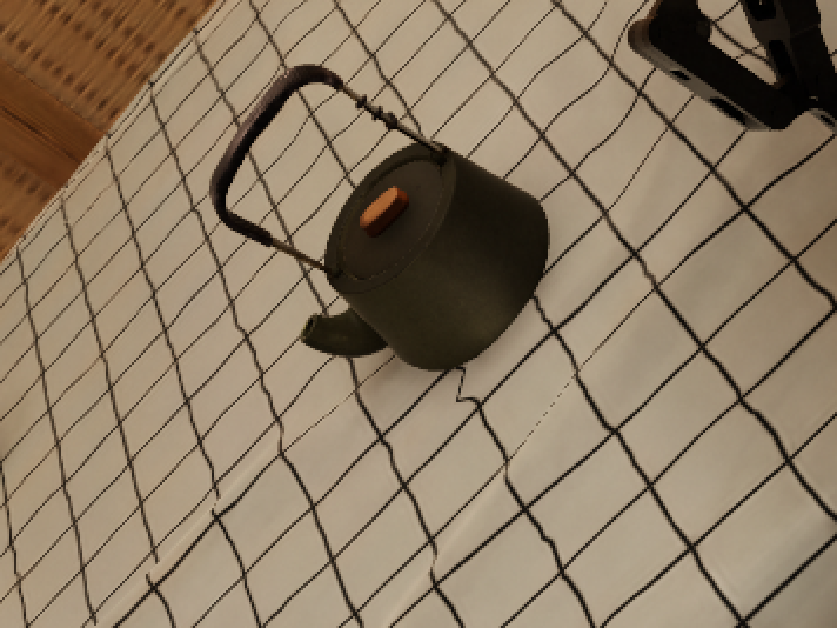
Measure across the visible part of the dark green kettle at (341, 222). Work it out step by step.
True size ~ 13.8 cm
Edge pixels: (226, 150), (509, 326)
Apparent size = sqrt((509 - 226)**2 + (326 - 150)**2) = 333 px
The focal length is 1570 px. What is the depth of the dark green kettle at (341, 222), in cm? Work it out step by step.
Distance = focal length * true size / apparent size = 1570 * 13.8 / 333 = 65.1 cm
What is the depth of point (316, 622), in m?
0.68
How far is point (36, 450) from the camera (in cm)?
92.1
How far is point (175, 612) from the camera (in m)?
0.75
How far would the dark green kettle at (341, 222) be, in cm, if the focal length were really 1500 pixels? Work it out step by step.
Distance = focal length * true size / apparent size = 1500 * 13.8 / 333 = 62.2 cm
